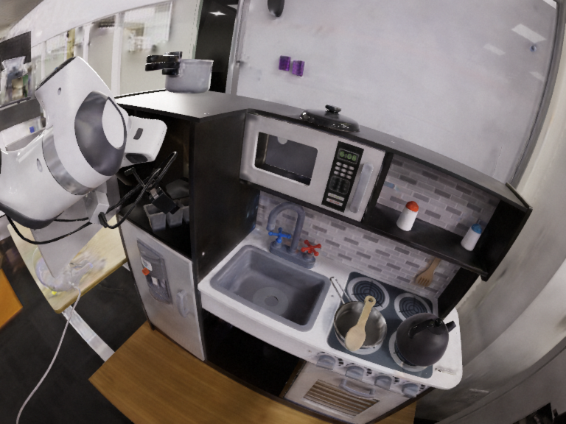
From the lens, the black lid near (329,118) is about 41.9cm away.
Seen from the camera, the microwave door near (301,159) lies at a depth of 49.0cm.
The estimated depth of the grey pot near (175,79) from the camera is 52.4cm.
The camera's distance to the point at (40,191) comes out to 18.3cm.
distance from the microwave door near (301,159) to the toy kitchen cabinet door near (167,311) is roughly 60.3cm
